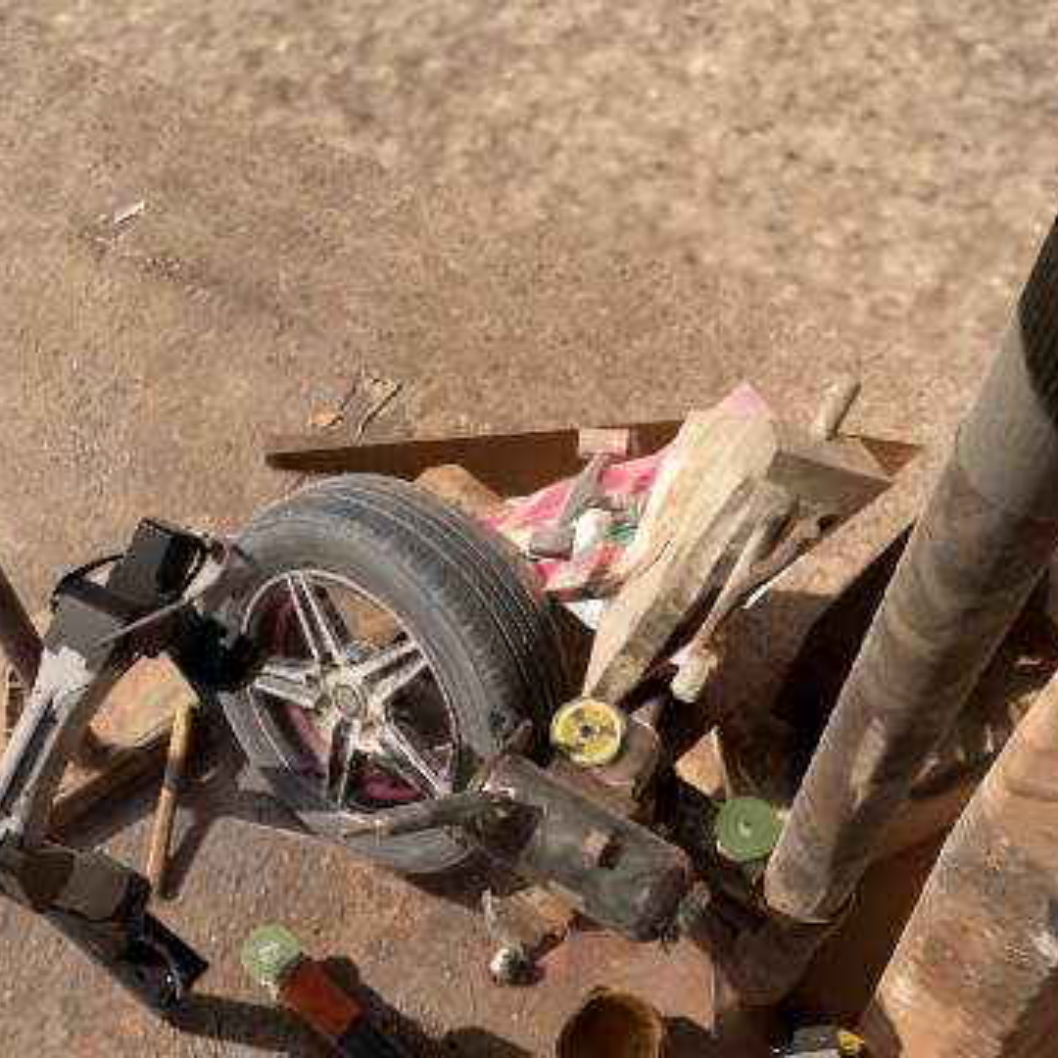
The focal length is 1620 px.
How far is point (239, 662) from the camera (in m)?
1.648
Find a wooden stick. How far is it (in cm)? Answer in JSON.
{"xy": [160, 856], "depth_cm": 225.2}
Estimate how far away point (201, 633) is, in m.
1.635
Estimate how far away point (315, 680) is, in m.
2.100
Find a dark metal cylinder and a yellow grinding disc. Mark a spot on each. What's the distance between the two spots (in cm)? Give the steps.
Dark metal cylinder: pixel (542, 841), depth ≈ 163.5 cm
Yellow grinding disc: pixel (598, 750), depth ≈ 176.0 cm
Offset in the image plane ≈ 9.9 cm
Depth offset = 176.0 − 163.5 = 12.5 cm
Total distance = √(offset in the image plane² + depth offset²) = √(9.9² + 12.5²) = 15.9 cm
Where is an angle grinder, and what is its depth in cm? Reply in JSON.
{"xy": [280, 974], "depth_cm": 212.0}
